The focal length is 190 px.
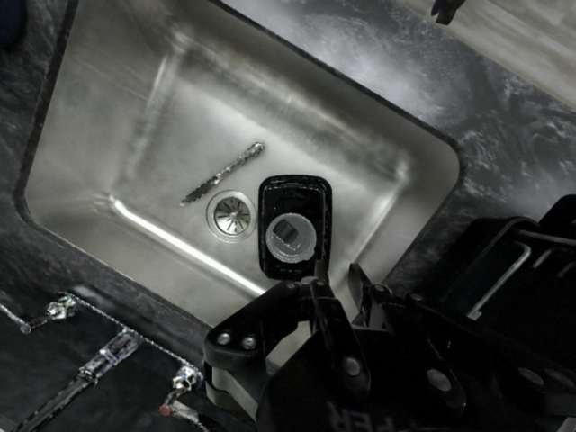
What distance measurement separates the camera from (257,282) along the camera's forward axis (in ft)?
1.37

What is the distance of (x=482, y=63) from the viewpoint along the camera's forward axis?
0.660 ft

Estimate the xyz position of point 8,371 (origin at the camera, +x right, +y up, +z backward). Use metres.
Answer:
(-0.345, -0.192, -0.230)

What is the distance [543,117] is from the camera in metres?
0.20

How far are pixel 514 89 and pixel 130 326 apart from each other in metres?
0.56

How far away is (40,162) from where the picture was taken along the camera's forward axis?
286 mm

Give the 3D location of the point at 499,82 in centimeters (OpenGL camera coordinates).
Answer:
(23.0, 14.6, -20.3)

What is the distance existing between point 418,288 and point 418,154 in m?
0.21

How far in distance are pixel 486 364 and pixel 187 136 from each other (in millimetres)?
481

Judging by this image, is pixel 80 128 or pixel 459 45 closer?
pixel 459 45

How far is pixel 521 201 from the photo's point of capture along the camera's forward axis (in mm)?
219

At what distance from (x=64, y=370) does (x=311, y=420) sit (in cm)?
40.4

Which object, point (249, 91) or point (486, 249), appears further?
point (249, 91)

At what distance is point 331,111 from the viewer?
0.34 meters

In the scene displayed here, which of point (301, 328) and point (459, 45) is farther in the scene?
point (301, 328)

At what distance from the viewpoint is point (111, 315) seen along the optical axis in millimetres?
269

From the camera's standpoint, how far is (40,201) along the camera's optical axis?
30.6 cm
